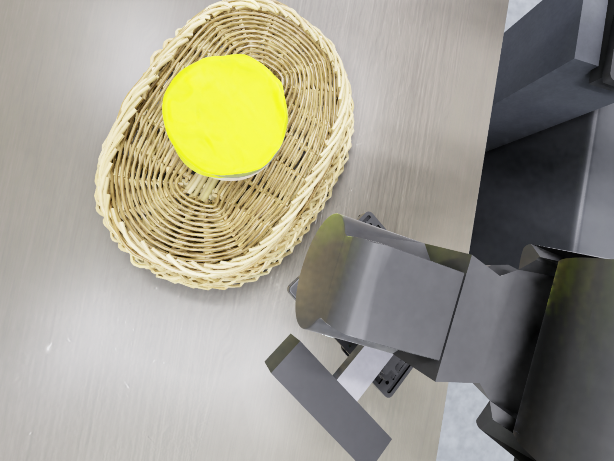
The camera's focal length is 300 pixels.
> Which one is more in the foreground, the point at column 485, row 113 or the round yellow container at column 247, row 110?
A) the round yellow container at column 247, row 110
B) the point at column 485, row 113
A
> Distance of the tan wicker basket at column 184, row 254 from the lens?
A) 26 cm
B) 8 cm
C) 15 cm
A
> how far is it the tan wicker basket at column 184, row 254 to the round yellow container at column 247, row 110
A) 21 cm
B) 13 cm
B
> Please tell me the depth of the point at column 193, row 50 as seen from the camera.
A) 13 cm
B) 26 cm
B
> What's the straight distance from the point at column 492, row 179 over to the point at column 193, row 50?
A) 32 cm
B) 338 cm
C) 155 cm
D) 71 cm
D
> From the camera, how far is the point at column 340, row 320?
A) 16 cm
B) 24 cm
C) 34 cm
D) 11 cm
D
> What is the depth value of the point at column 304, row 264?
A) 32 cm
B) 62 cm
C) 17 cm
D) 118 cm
C
